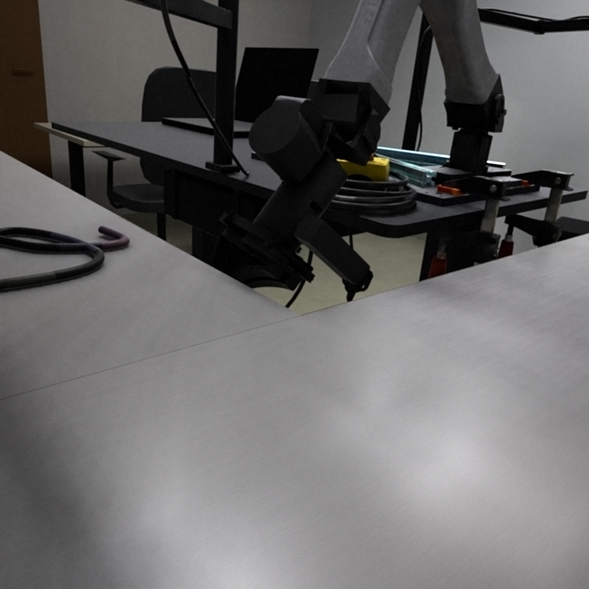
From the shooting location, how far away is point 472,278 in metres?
0.596

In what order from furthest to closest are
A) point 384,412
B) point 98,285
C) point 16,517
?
point 98,285 > point 384,412 > point 16,517

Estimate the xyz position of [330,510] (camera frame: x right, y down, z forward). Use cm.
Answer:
(1.7, 10.3, 25.4)

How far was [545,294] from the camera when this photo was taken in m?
0.568

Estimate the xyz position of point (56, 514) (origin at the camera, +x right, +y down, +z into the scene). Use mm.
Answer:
(-106, 98, 237)

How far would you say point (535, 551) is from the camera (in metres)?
0.241

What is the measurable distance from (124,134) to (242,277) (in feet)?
2.924

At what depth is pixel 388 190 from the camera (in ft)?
2.632

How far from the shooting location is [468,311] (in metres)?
0.504

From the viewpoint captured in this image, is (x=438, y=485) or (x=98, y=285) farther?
(x=98, y=285)

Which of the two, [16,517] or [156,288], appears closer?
[16,517]

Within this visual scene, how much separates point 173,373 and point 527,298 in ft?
1.242

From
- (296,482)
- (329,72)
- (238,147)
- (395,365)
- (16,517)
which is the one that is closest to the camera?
(16,517)

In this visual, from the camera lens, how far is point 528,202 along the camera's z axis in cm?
85.4

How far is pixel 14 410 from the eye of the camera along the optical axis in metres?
0.304

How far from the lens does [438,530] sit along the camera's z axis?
9.76 inches

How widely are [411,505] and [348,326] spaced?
0.202 m

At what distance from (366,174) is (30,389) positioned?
50.8cm

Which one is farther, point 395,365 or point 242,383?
point 395,365

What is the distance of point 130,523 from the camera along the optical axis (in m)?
0.236

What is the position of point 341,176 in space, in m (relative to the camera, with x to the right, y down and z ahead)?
(0.050, -0.126, 0.567)

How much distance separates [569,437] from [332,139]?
364mm

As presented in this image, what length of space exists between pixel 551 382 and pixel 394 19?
40.9 cm
